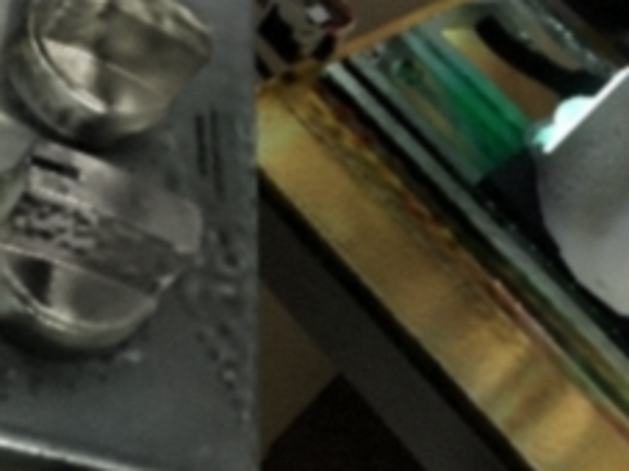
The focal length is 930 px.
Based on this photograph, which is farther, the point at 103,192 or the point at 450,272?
the point at 450,272

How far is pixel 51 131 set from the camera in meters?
0.268

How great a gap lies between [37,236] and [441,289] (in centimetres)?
38.3

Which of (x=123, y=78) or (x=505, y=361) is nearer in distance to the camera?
(x=123, y=78)

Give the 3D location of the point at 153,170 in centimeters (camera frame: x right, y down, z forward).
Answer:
(-5.0, -2.0, 28.7)

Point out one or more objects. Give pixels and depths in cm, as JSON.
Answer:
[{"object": "range knob", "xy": [95, 84], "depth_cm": 26.0}]

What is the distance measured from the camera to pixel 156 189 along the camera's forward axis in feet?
0.738

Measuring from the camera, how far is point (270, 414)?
1302 millimetres

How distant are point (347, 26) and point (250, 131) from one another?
299 mm

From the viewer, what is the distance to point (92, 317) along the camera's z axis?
221mm

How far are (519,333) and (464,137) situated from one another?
144 mm

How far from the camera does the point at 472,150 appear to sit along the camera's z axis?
639mm

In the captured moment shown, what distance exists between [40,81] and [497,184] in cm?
36.4

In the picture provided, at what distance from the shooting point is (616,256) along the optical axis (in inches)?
21.03

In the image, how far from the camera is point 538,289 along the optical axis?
556 mm

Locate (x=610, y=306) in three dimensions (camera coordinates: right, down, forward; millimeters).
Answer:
(170, 40, 548)

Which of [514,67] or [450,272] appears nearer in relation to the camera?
[450,272]

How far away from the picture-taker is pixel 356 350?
1.954 ft
